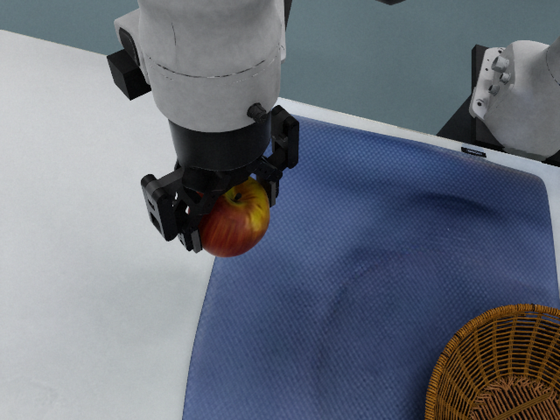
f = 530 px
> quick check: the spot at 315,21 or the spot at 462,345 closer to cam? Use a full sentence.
In the comparison between the spot at 315,21 and the spot at 462,345, the closer to the camera is the spot at 462,345.
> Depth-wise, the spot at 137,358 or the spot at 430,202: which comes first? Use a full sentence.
Between the spot at 137,358 and the spot at 430,202, the one that comes first in depth is the spot at 137,358.
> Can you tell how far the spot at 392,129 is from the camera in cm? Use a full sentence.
From where the picture was taken, the spot at 392,129 is about 73.4 cm away.
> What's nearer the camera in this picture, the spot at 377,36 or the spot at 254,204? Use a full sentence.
Between the spot at 254,204 and the spot at 377,36, the nearer to the camera turns out to be the spot at 254,204.
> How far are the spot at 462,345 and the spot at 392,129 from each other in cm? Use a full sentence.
The actual distance between the spot at 462,345 and the spot at 392,129 is close to 30.4 cm.
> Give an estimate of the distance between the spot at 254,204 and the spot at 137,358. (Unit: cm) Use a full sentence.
The straight-line distance between the spot at 254,204 and the spot at 137,358 is 21.9 cm.
